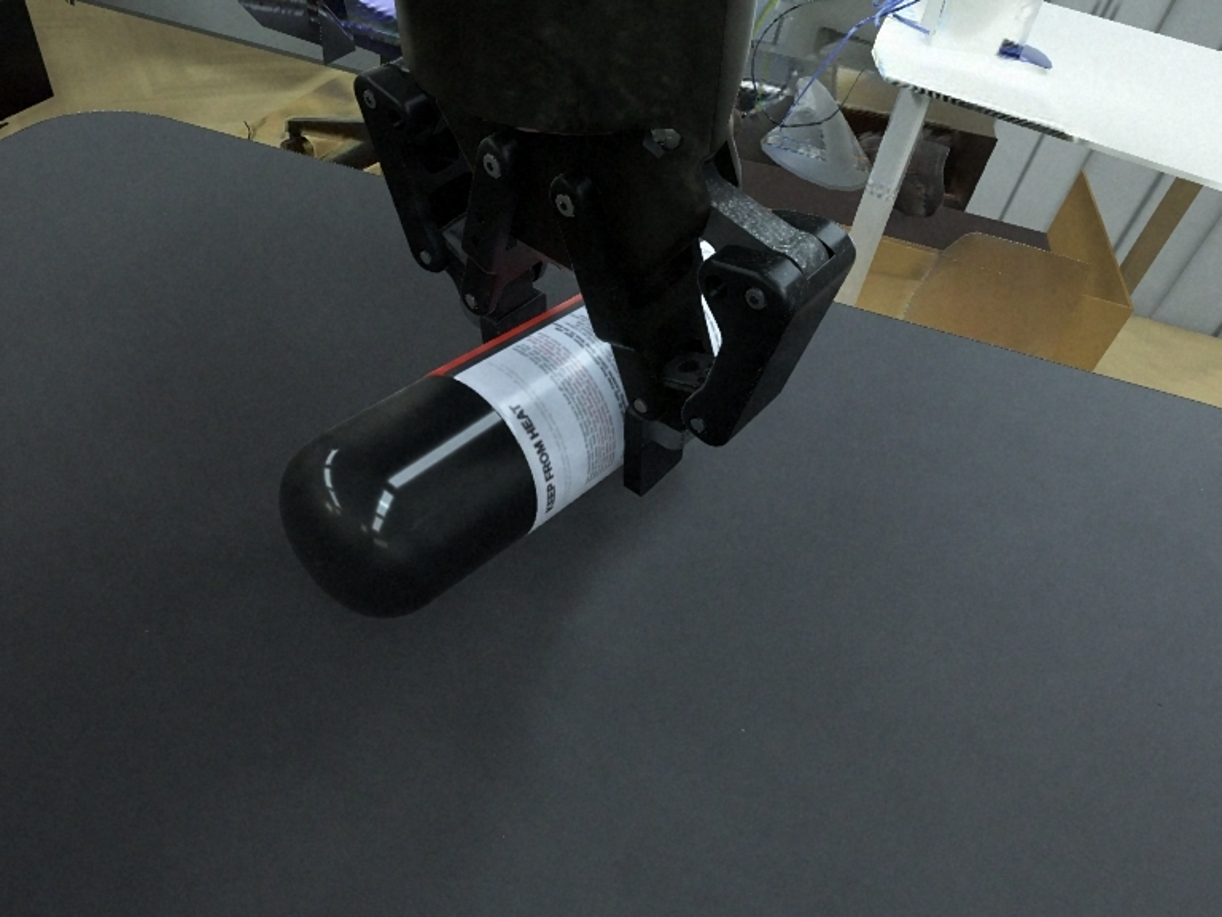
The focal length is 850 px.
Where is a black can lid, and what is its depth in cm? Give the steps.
Position in the image: (387, 548)
Edges: (302, 566), (510, 428)
Span in pixels = √((510 − 302)² + (566 − 428)²) = 250 px
Real span ≈ 6.1 cm
Distance from the camera = focal length × real span / span in pixels = 850 × 6.1 / 250 = 20.7 cm
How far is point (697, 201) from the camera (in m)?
0.178
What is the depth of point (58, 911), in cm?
20.2
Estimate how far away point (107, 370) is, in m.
0.338
